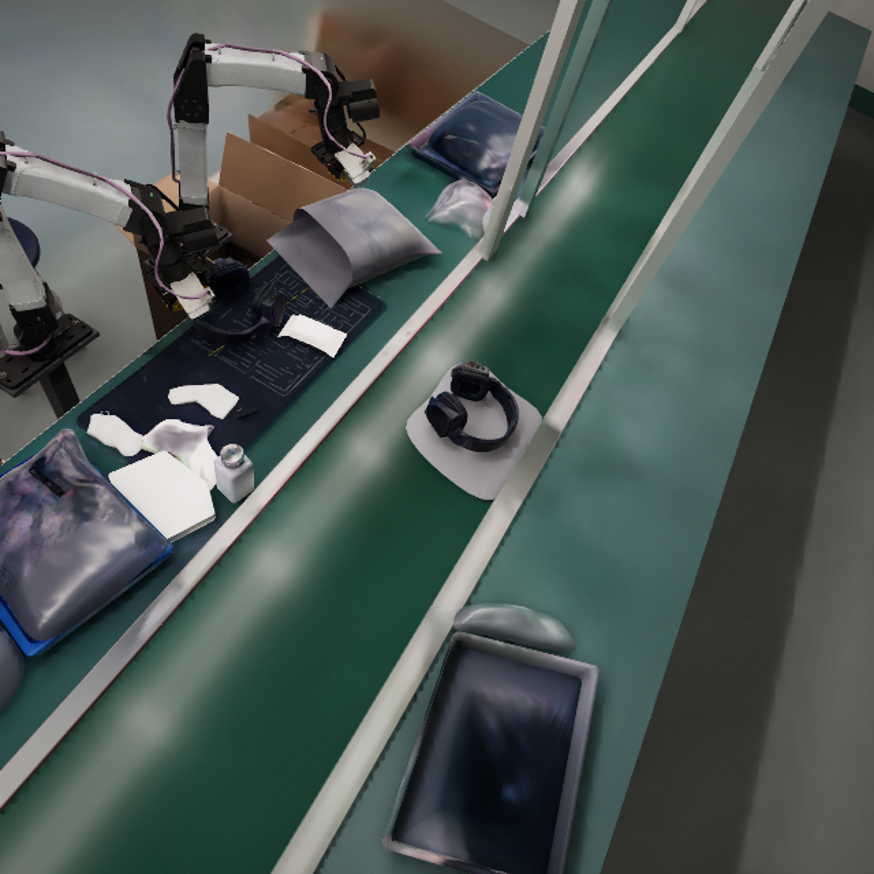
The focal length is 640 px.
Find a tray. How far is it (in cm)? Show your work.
Position in the image: (505, 795)
Endpoints: (416, 740), (581, 781)
Size in pixels = √((581 − 416)² + (781 − 740)²) = 170 px
True size ≈ 27.7 cm
Depth = focal length × true size / size in pixels = 640 × 27.7 / 170 = 104.3 cm
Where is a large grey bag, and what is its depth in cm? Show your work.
Position in the image: (361, 227)
Endpoints: (311, 286), (394, 207)
Size in pixels = √((394 − 311)² + (286 − 207)²) = 115 px
True size ≈ 29.4 cm
Depth = focal length × true size / size in pixels = 640 × 29.4 / 115 = 163.6 cm
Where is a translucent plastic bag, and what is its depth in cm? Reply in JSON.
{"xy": [47, 578], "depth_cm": 99.0}
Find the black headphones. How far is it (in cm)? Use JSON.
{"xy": [473, 381], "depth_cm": 140.4}
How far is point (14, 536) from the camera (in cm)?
101.1
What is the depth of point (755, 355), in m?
1.77
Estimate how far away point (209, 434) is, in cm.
127.3
